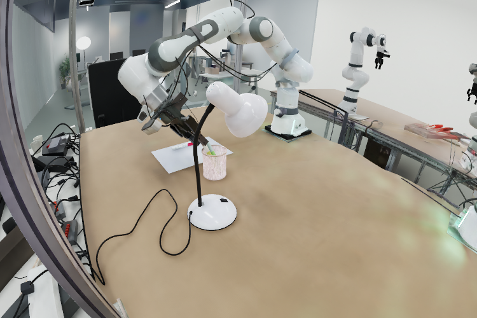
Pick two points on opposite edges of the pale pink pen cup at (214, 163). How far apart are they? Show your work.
Real size ≈ 13.0 cm
Edges: (214, 144), (214, 180)
Size in pixels = 180 - 144 = 36 px
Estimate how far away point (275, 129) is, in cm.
116.2
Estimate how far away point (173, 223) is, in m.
0.569
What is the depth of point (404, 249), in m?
0.546
